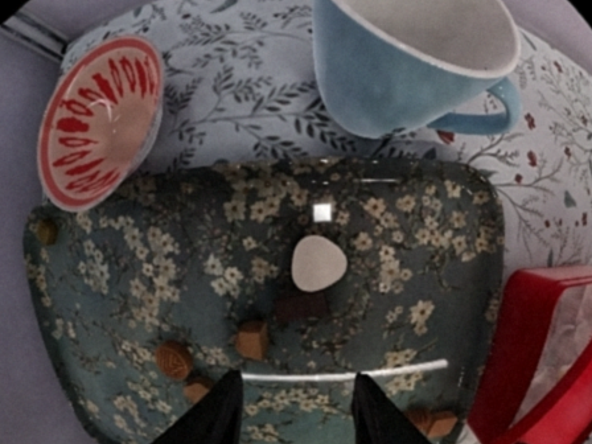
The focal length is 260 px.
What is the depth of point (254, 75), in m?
0.158
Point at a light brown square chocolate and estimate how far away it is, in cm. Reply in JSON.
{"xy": [253, 338], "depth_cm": 15.4}
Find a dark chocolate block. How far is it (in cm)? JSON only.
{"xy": [308, 301], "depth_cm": 15.1}
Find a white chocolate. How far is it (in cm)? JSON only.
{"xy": [313, 259], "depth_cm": 15.0}
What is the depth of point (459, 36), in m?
0.079
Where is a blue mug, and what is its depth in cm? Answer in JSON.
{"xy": [379, 81], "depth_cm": 7.2}
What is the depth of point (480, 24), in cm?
6.2
